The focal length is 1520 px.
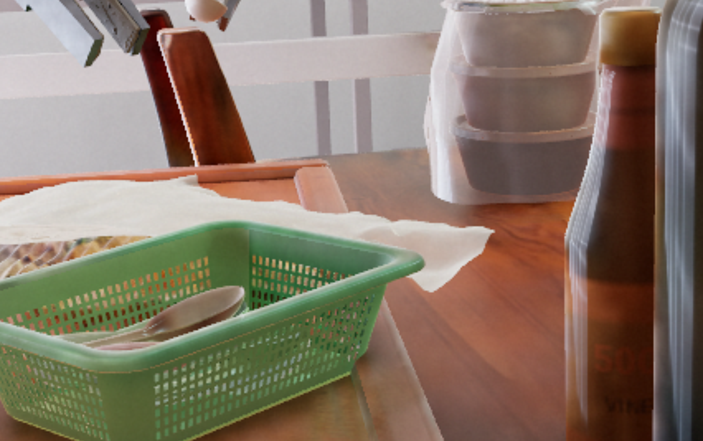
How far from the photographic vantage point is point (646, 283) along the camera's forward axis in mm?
767

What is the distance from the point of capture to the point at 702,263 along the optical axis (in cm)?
58.9

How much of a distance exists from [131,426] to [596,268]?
0.267m

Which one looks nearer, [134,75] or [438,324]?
[438,324]

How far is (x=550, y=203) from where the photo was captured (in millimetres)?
1435

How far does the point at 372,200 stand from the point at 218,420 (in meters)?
0.821

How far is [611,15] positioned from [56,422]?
33.5 cm

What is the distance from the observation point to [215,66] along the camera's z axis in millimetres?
1195

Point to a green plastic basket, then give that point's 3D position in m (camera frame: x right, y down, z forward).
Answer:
(121,388), at (-0.094, 0.069, 0.619)

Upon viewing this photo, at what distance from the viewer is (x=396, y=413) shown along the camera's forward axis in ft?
2.154

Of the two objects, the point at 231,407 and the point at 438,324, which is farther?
the point at 438,324

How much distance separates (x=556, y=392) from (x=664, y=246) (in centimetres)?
35.1

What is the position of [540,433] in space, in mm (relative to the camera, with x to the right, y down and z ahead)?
(109, 123, 882)

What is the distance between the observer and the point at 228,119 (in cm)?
120.6

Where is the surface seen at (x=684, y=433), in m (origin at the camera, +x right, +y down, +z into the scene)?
(0.133, 0.085, 0.612)

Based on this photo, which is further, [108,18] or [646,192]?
[646,192]

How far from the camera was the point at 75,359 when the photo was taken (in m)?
0.604

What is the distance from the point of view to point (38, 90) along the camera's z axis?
255.2 centimetres
